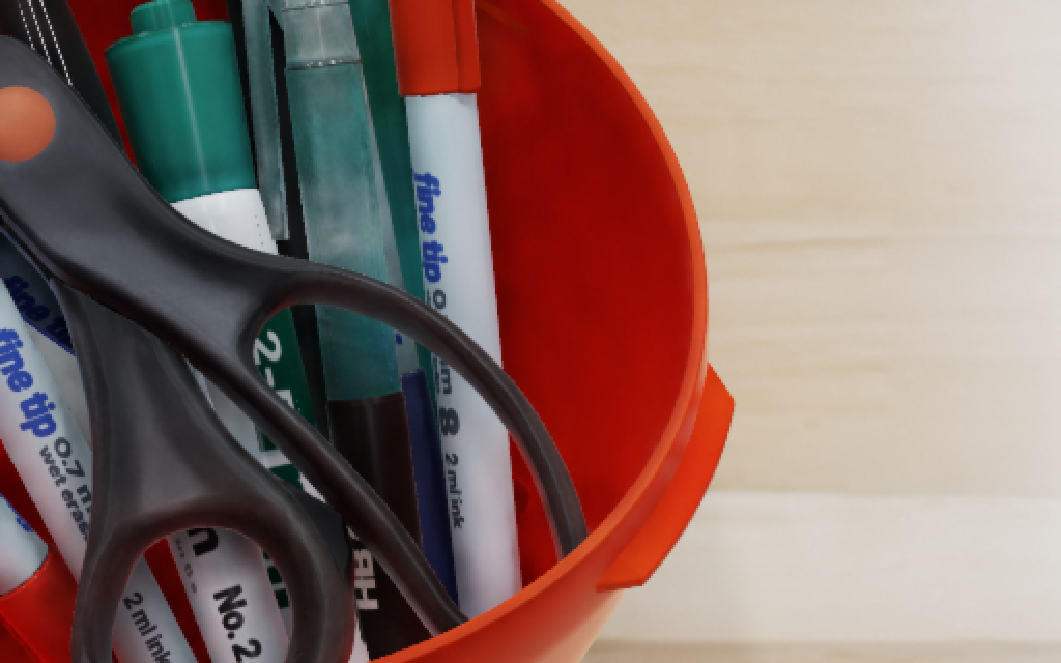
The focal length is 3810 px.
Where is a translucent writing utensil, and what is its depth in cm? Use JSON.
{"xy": [309, 48], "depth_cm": 52.7}
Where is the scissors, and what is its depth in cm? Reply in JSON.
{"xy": [135, 332], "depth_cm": 50.8}
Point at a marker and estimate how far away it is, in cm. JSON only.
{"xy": [434, 127], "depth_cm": 53.3}
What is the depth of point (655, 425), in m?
0.53
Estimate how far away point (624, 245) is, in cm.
54.4
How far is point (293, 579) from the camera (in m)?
0.50
